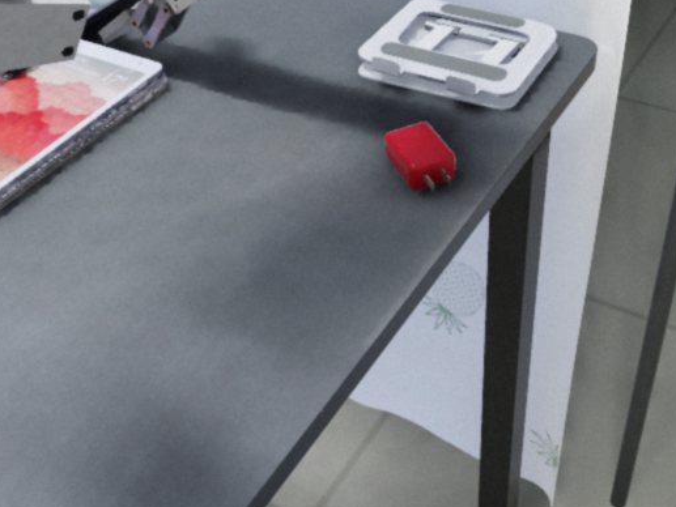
Operator: What depth does the camera see the point at <641, 451> at? Use cm.
Robot: 134.4cm
Operator: distance from camera to the red plug charger at <409, 144>? Use cm.
Robot: 64.8cm
Operator: How far is the white folded tablet stand at <458, 51> from where the picture was taken? Use cm.
Robot: 76.8cm
Operator: Between the point at <266, 420> and the point at <20, 152>, which is at greater depth?
Robot: The point at <20, 152>
